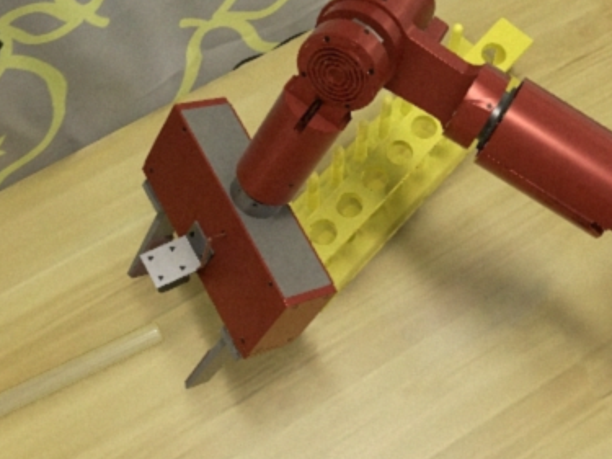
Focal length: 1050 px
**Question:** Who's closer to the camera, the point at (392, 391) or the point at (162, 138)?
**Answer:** the point at (162, 138)

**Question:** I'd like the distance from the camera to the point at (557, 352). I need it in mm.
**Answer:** 878 millimeters

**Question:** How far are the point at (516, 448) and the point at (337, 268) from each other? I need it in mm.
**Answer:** 213 millimeters

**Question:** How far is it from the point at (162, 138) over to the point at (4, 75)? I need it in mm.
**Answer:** 173 millimeters

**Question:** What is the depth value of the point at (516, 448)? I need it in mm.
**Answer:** 849 millimeters

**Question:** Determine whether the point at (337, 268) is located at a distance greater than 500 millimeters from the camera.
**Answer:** yes

